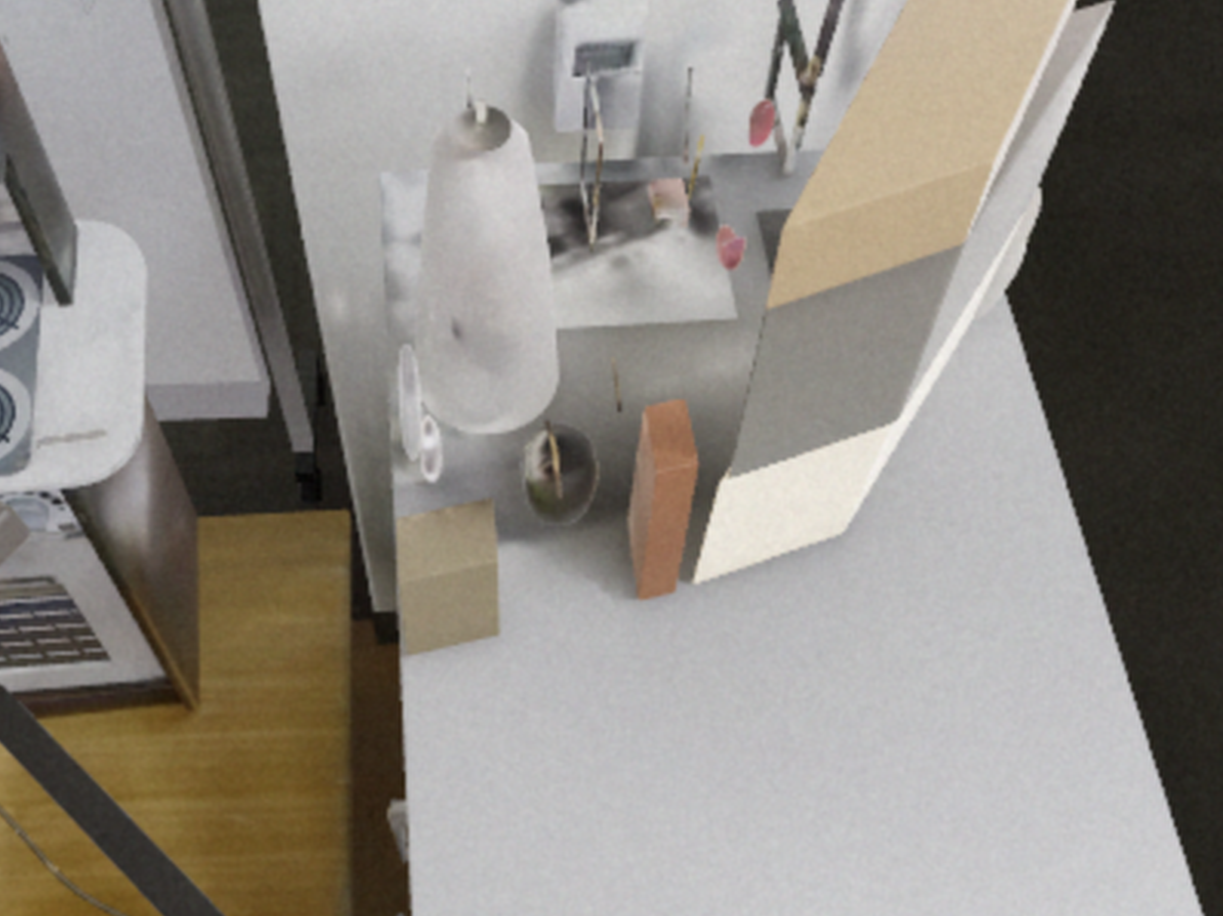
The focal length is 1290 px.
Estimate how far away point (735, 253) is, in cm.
77.7
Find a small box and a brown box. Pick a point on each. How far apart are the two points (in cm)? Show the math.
Small box: at (450, 588), depth ≈ 76.8 cm
Brown box: at (659, 554), depth ≈ 79.6 cm
Offset in the image plane ≈ 12.9 cm
Depth offset = 79.6 - 76.8 = 2.8 cm
Total distance = √(offset in the image plane² + depth offset²) = √(12.9² + 2.8²) = 13.2 cm
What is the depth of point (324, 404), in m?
2.194
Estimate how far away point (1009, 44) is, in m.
0.625
